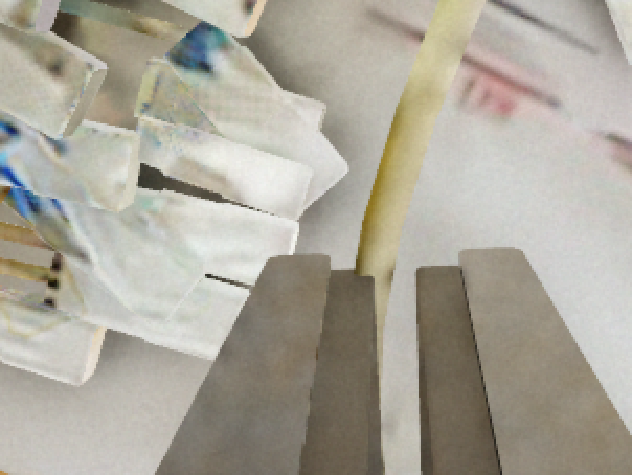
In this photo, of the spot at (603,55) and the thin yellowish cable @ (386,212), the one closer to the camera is the thin yellowish cable @ (386,212).
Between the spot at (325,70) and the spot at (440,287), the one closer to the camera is the spot at (440,287).
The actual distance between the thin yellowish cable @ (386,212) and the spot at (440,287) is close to 0.6 centimetres.
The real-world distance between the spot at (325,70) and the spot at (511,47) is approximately 3.0 centimetres.
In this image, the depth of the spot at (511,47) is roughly 18.9 centimetres.
